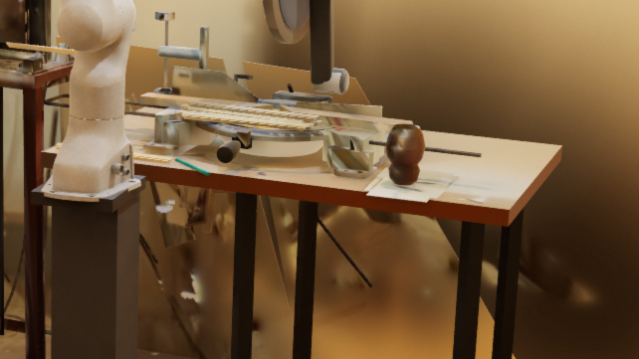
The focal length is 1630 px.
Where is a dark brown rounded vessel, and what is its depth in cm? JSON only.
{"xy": [409, 155], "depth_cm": 339.5}
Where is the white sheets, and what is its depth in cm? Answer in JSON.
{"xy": [434, 189], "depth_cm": 341.6}
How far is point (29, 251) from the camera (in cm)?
381.1
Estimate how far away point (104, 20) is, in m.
3.12
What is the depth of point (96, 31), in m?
3.11
